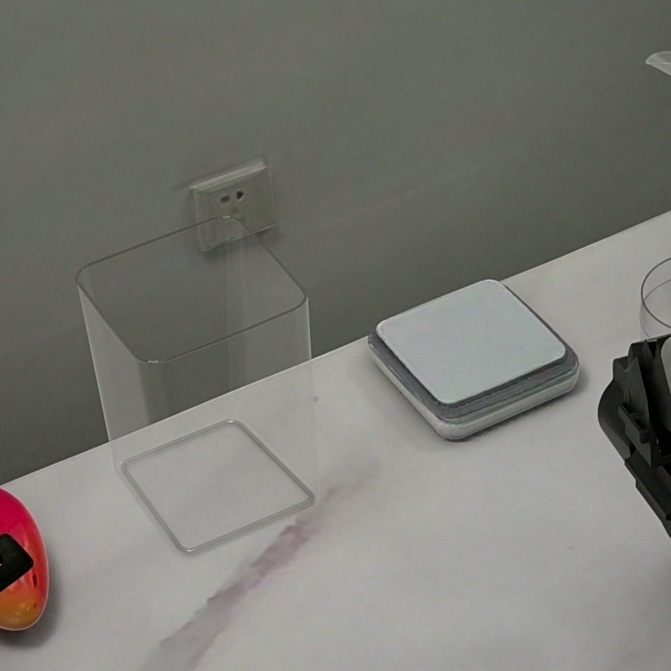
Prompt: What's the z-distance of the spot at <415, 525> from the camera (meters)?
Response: Roughly 1.44 meters from the viewpoint.

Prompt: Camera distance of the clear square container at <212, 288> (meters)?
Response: Somewhere near 1.47 meters.

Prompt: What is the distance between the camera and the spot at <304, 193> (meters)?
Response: Estimated at 2.45 meters.

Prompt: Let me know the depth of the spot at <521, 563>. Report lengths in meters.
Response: It's about 1.41 meters away.

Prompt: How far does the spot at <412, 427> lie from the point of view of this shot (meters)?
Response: Looks like 1.52 meters.

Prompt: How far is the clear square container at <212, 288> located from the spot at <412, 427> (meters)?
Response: That's roughly 0.17 meters.

